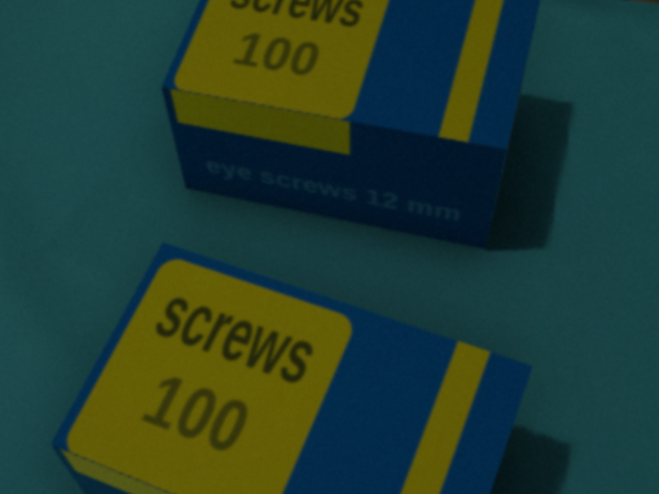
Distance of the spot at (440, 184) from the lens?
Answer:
179 millimeters.
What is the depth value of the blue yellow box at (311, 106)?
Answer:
172 millimeters.
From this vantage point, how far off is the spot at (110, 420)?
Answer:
142 millimeters.
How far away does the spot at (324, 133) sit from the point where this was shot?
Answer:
175 millimeters.
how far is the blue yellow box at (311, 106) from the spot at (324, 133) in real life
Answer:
5 millimeters.
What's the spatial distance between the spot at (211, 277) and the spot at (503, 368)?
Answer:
45 millimeters.
